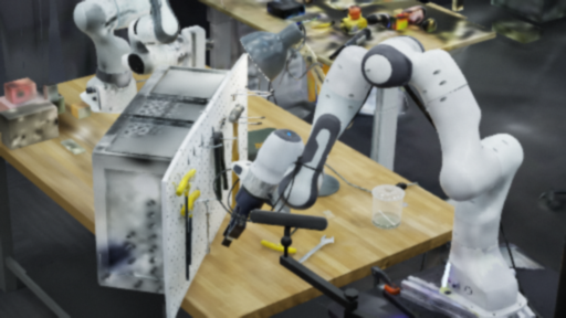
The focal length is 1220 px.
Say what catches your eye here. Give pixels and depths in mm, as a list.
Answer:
- hammer (238, 113): 3312 mm
- desk lamp (274, 52): 3431 mm
- clear container (386, 215): 3426 mm

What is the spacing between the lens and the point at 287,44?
136.18 inches

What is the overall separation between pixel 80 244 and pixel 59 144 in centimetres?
95.4

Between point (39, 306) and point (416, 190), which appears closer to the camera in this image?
point (416, 190)

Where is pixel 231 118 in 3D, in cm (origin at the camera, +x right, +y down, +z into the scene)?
(-13.9, -10.9, 328.9)

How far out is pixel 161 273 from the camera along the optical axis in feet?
10.21

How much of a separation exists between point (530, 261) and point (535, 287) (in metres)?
0.12

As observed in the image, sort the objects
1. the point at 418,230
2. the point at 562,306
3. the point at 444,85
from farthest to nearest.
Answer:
the point at 418,230 > the point at 444,85 > the point at 562,306

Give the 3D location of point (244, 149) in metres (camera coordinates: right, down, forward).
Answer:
(-0.114, -0.028, 3.640)

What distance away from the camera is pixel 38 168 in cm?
374.0

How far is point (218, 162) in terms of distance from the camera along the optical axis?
3.25 metres

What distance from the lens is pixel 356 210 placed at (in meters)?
3.55

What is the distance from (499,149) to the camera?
2.84 meters

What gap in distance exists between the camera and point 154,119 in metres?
3.17

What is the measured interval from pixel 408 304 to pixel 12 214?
2408mm

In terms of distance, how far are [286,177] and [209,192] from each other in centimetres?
37.7

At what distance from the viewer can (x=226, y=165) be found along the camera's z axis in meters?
3.45

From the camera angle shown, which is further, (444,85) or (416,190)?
(416,190)
